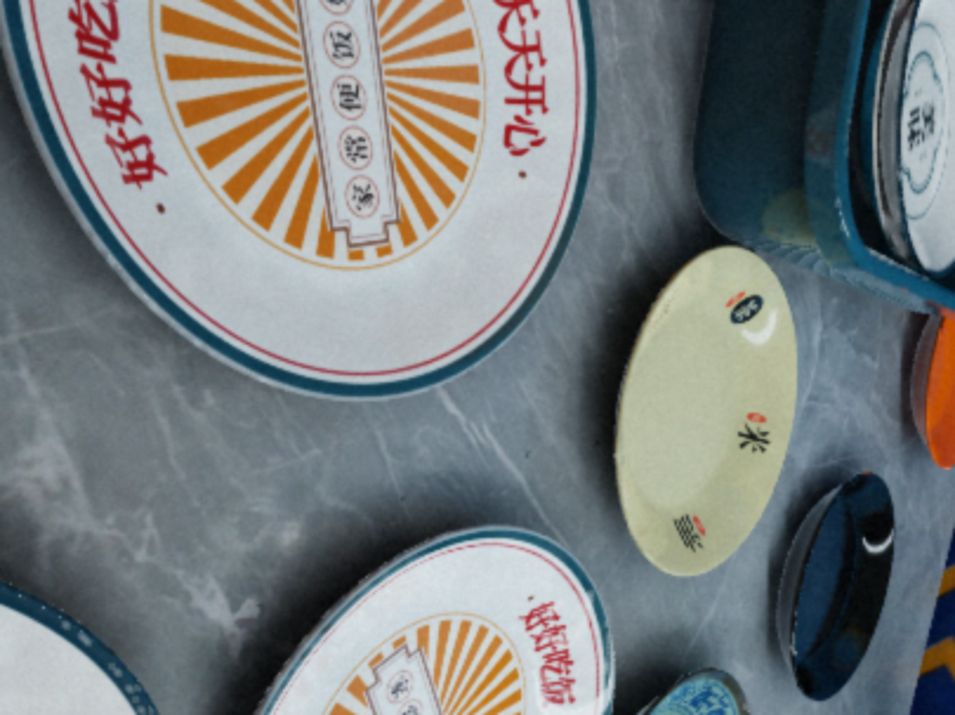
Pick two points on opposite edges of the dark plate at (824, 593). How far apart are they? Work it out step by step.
True span ≈ 14.2 cm
Opposite edges: (806, 695), (862, 471)
Apparent span = √((862 − 806)² + (695 − 471)²) = 231 px
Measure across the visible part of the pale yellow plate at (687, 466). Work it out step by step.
True span ≈ 14.6 cm
Opposite edges: (677, 575), (732, 245)
Apparent span = √((732 − 677)² + (575 − 245)²) = 335 px
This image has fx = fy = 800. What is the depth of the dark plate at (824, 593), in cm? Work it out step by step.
Depth = focal length × true span / apparent span = 800 × 14.2 / 231 = 49.2 cm
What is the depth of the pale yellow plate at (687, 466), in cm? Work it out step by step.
Depth = focal length × true span / apparent span = 800 × 14.6 / 335 = 34.9 cm
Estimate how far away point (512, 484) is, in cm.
30.5
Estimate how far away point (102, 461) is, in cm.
19.9
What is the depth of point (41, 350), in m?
0.185
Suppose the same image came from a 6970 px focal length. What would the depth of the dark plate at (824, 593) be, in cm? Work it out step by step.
Depth = focal length × true span / apparent span = 6970 × 14.2 / 231 = 428.5 cm
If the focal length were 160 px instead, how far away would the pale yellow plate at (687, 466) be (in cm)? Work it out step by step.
Depth = focal length × true span / apparent span = 160 × 14.6 / 335 = 7.0 cm
